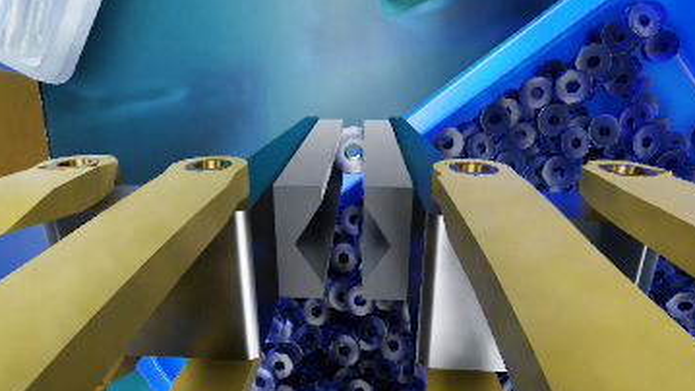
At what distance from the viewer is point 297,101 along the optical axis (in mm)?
205

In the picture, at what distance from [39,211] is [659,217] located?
0.061 m

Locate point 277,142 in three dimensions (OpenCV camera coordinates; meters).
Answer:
(-0.016, -0.012, 0.089)

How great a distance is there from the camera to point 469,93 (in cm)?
16.2

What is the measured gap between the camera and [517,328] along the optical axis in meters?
0.022

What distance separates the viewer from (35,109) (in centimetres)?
58.7

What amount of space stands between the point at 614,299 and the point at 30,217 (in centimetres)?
5.0

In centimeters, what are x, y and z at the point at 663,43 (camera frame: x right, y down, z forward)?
(14.7, -7.1, 19.3)

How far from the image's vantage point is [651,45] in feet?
0.626

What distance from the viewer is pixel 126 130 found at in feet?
0.687

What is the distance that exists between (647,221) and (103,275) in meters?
0.047

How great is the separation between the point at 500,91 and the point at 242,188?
17.9cm

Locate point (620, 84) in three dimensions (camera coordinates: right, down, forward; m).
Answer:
(0.123, -0.051, 0.186)

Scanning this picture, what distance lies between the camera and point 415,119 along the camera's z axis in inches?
6.45

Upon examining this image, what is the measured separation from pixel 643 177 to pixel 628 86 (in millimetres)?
171

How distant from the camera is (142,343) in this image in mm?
56

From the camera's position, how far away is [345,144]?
0.124 metres

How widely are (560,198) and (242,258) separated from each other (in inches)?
1.66
